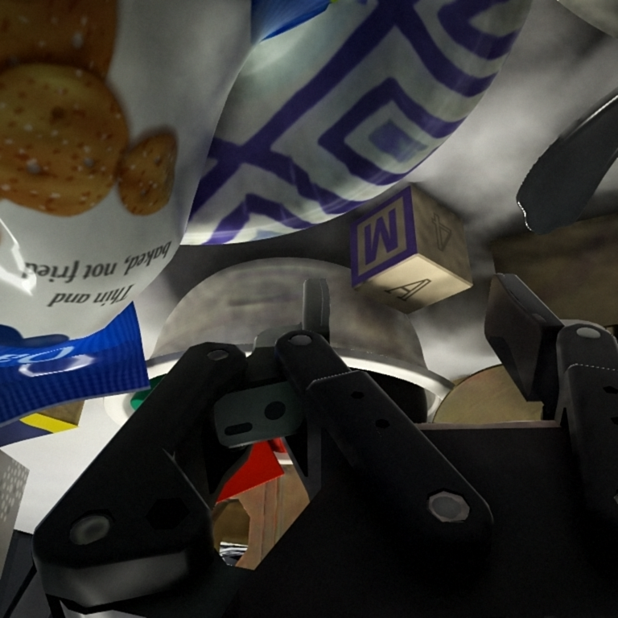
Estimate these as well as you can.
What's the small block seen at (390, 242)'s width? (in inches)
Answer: The small block seen at (390, 242): about 1.8 inches.
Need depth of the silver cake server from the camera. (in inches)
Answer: Roughly 5.5 inches from the viewpoint.
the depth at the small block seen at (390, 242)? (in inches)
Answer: Its depth is about 7.3 inches.
